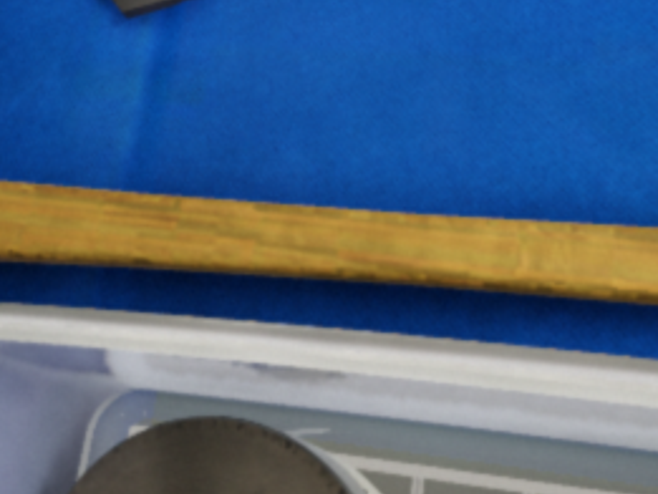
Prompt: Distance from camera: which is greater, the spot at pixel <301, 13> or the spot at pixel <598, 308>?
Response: spot at pixel <301, 13>

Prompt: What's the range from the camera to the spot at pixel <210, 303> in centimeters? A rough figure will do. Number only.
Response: 22

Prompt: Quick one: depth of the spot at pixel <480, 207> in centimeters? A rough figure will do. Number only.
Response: 21

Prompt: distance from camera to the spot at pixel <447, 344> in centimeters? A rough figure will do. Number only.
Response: 12

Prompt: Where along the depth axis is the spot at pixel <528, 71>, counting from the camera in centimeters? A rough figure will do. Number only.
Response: 22

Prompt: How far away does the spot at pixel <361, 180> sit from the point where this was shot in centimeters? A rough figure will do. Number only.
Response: 22

